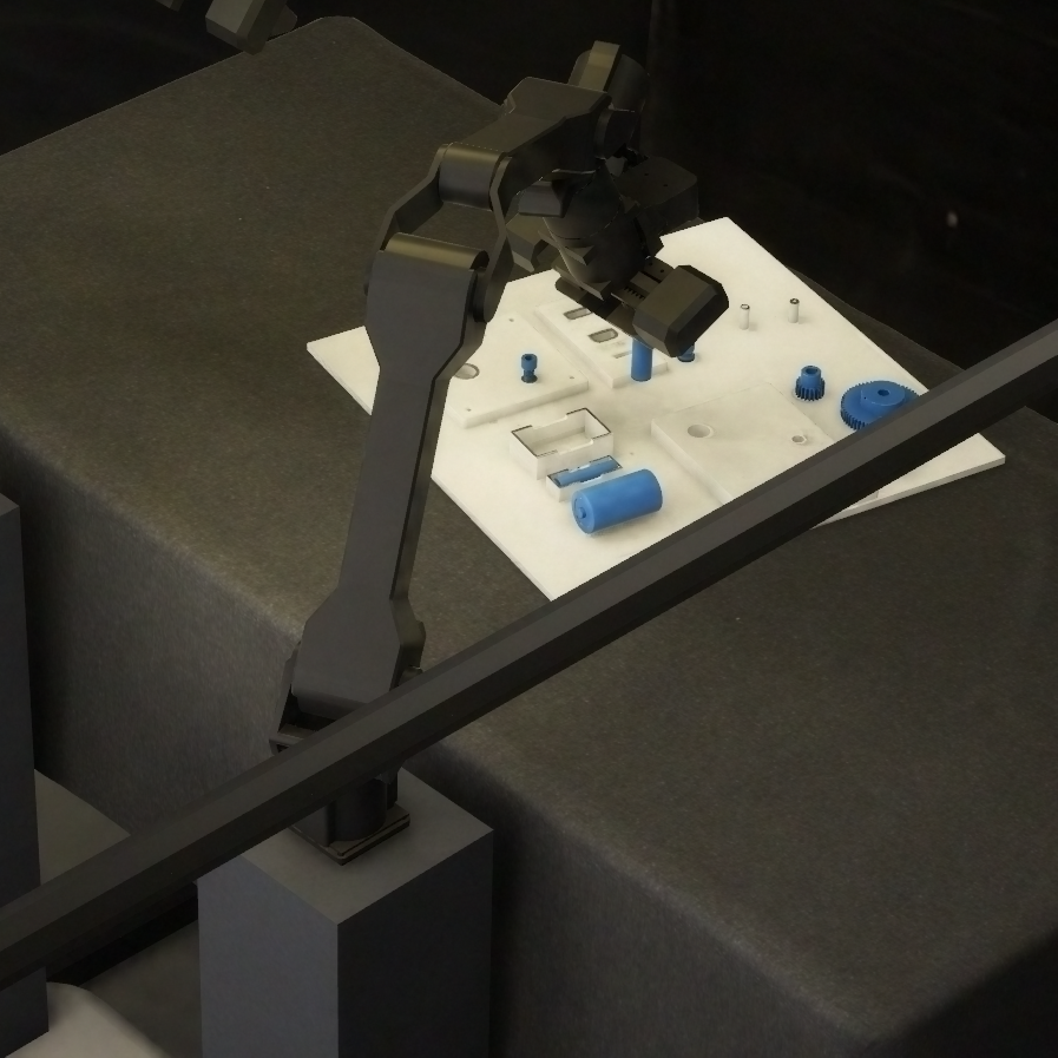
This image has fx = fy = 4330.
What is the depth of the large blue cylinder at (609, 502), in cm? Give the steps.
True size ≈ 6.6 cm
Opposite edges: (573, 515), (660, 486)
Size in the image = √((660 - 573)² + (515 - 486)²) = 92 px
Distance from the camera = focal length · true size / size in the image = 4330 · 6.6 / 92 = 310.6 cm
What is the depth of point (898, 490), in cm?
318.6
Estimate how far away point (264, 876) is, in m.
2.841
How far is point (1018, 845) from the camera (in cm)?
286.8
